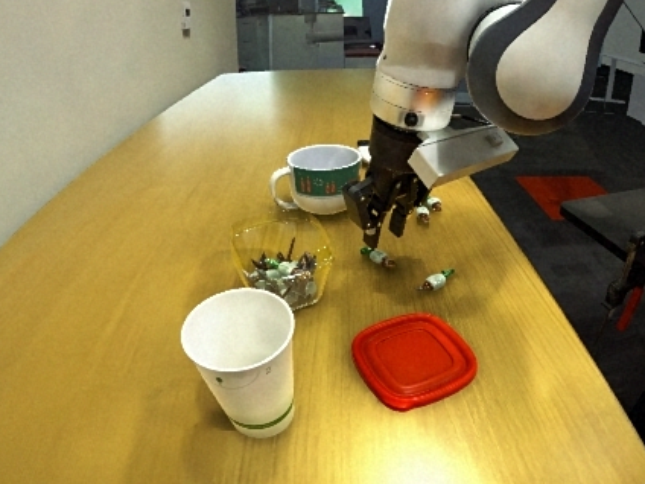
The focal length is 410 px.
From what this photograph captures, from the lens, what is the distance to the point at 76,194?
805 millimetres

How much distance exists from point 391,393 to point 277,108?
1135 millimetres

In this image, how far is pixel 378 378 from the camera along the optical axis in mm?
378

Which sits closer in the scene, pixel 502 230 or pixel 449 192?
pixel 502 230

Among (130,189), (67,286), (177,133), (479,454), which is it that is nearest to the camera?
(479,454)

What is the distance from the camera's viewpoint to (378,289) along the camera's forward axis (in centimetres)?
50.0

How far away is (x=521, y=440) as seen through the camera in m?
0.301

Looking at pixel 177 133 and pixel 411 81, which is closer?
pixel 411 81

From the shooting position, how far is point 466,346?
39.3cm

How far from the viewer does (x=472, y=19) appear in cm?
31.7

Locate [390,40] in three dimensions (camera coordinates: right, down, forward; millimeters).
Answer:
(58, -188, 350)

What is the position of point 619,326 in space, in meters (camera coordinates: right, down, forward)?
(0.493, 0.154, 0.560)

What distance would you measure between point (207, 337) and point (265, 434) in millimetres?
96

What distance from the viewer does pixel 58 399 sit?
0.361m

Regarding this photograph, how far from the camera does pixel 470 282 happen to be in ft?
1.634

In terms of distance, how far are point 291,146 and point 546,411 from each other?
80.5cm

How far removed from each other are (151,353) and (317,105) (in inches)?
42.65
